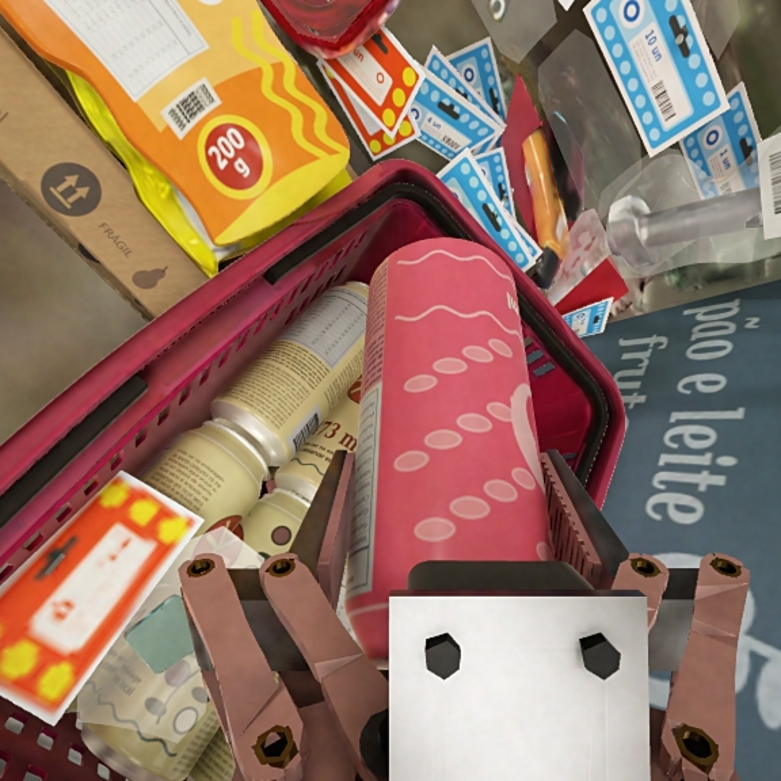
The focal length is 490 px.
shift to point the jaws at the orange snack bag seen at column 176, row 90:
Left: 139 mm, up: 145 mm
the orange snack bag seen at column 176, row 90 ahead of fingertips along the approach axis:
147 mm
